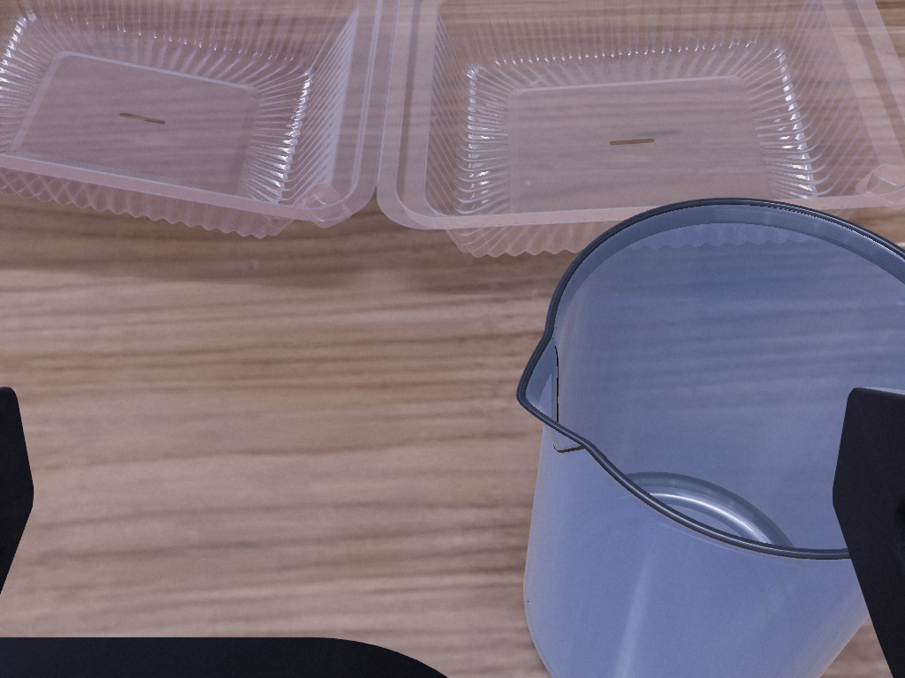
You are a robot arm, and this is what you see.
How far must the arm move sideways so the gripper is aligned with pixel (132, 386), in meters? A rough figure will do.
left by 0.08 meters
what in-plane offset gets the end effector aligned with pixel (60, 531) in the wrist cam view
Give it in meters. A rough figure will do.
left by 0.09 meters / down by 0.08 meters
What horizontal-and-vertical displacement aligns the gripper with pixel (851, 677), in meters? A rough figure will do.
right by 0.09 meters / down by 0.10 meters
What is the depth gap between the gripper fingertips and pixel (851, 677), along the approach direction only, in meters? A rough figure will do.
0.08 meters
Please report the distance between the lens and pixel (132, 386). Give it in meters. A rough figure will do.
0.27 meters
What's the forward offset of pixel (60, 531) from the fingertips along the tool axis, in meters? A rough figure will do.
0.11 meters
